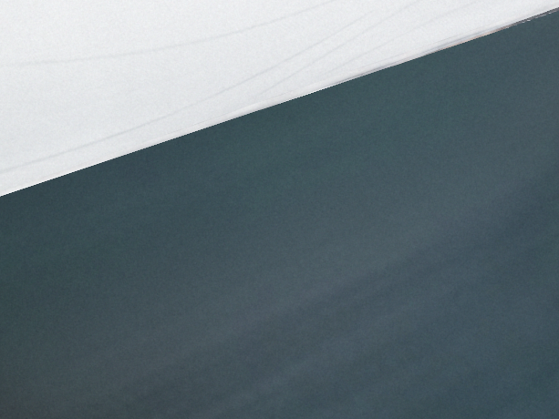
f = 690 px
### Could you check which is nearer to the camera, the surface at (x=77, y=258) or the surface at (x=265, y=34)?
surface at (x=77, y=258)

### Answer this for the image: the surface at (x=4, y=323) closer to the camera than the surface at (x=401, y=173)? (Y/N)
Y

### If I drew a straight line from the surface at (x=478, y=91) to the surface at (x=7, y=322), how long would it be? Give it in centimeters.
36.4

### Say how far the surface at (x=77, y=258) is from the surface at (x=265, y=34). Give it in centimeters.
20.2

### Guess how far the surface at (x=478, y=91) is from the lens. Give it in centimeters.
52.2

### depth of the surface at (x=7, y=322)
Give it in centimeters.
39.5

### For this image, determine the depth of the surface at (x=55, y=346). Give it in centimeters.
38.4

